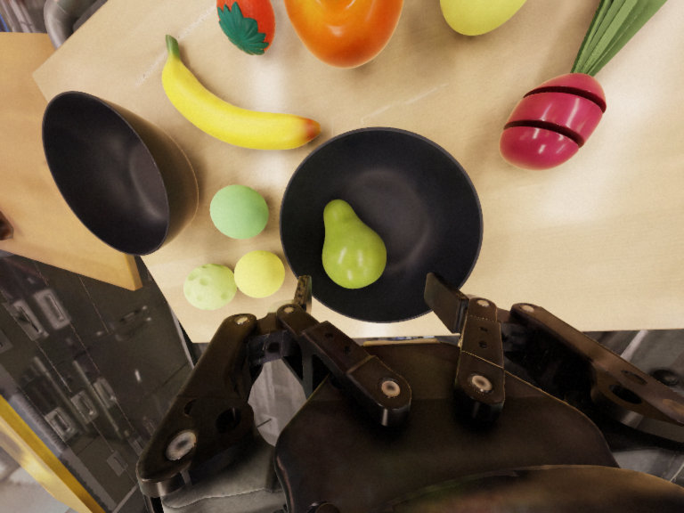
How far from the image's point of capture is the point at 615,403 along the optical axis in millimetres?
62

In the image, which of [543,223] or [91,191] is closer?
[543,223]

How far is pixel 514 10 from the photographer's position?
140 mm

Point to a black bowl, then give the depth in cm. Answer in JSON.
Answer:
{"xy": [93, 147], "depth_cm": 27.9}

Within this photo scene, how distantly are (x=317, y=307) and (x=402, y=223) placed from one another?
0.167 metres

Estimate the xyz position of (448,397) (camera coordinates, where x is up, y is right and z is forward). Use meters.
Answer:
(-0.041, 0.031, 0.066)

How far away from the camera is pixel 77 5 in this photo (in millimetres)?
274

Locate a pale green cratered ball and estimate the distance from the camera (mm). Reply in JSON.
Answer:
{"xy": [197, 289], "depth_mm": 285}

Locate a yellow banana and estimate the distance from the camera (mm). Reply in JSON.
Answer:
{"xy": [247, 128], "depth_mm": 212}

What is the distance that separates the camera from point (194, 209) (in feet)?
0.935

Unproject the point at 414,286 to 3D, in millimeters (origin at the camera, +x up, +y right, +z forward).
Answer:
(-31, 76, 235)

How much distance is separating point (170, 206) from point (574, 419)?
31.5cm

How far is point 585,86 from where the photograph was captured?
0.449 ft

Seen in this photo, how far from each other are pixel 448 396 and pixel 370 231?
6.49 inches

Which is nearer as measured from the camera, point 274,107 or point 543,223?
point 543,223

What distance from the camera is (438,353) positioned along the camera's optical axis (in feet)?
0.267

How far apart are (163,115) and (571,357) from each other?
407 mm

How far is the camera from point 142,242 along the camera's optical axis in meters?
0.301

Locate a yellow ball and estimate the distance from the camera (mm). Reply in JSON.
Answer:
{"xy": [261, 272], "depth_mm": 258}

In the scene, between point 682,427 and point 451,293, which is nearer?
point 682,427

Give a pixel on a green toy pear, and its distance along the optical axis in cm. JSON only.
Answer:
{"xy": [367, 251], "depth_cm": 20.3}

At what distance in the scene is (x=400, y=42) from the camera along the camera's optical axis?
18.7 centimetres

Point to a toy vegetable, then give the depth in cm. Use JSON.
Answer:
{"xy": [604, 43], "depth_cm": 14.4}
